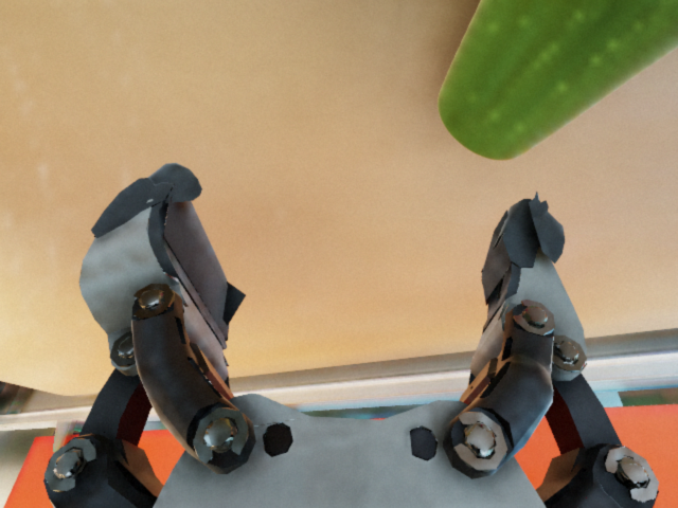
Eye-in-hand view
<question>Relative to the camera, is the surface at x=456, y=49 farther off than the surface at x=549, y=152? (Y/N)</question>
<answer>N.</answer>
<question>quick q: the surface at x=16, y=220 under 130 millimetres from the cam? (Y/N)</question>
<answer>N.</answer>
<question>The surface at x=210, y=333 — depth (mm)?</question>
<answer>103</answer>
